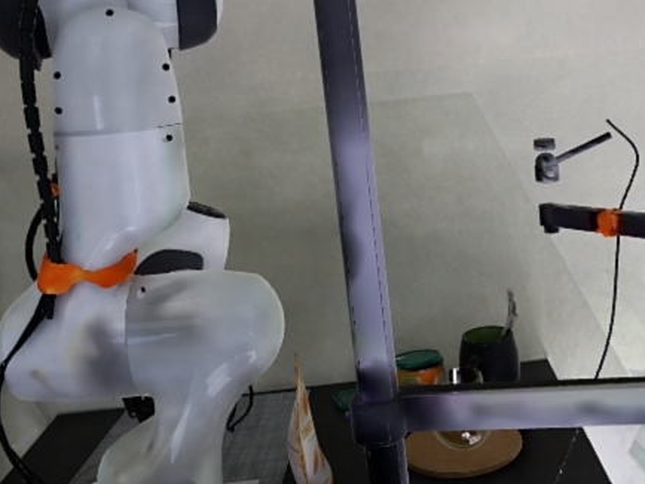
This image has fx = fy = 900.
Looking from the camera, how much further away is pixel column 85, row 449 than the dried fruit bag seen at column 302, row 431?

About 33.6 cm.

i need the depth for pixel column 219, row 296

About 85.0 cm.

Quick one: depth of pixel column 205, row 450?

About 88.5 cm.

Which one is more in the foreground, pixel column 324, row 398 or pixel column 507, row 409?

Pixel column 507, row 409.

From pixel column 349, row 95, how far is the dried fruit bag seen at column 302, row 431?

About 75.5 cm.

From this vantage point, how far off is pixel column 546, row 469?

About 129.3 cm.

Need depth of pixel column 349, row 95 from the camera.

About 60.5 cm.

